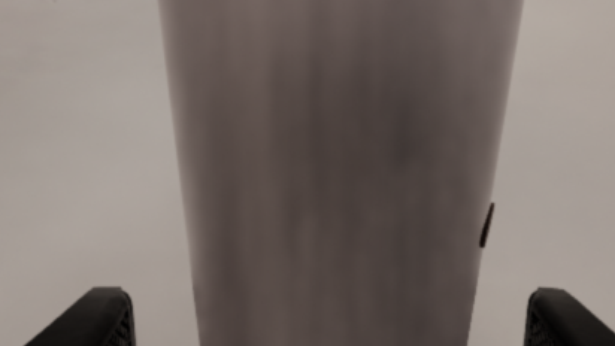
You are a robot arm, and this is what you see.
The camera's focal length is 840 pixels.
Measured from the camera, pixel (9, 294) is 319 mm away.
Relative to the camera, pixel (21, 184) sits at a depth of 361 mm.
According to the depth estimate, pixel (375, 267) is 67 mm from the camera.
